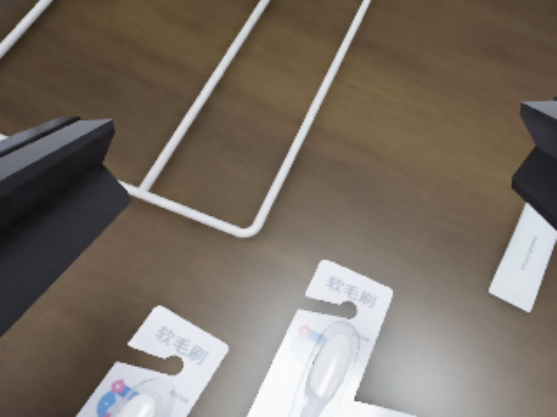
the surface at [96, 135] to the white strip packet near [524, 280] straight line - 228 mm.
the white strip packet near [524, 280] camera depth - 250 mm.
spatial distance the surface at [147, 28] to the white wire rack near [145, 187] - 119 mm.
